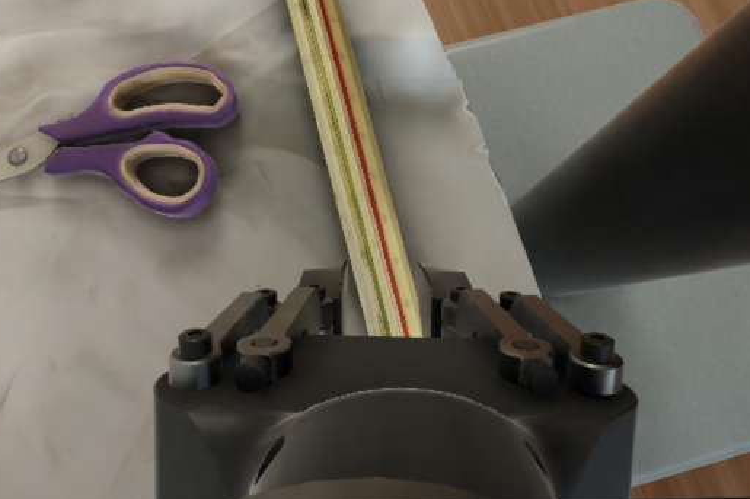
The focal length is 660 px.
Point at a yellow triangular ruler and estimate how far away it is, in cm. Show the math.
Position in the image: (325, 56)
Endpoints: (314, 114), (365, 101)
Size in pixels = √((365 - 314)² + (114 - 101)²) = 53 px
Real size ≈ 2.5 cm
Depth = focal length × real size / size in pixels = 660 × 2.5 / 53 = 31.1 cm
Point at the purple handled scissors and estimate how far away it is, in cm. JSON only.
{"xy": [35, 149], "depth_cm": 31.8}
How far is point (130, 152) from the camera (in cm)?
31.1
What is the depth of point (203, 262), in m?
0.314
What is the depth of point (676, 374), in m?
0.754
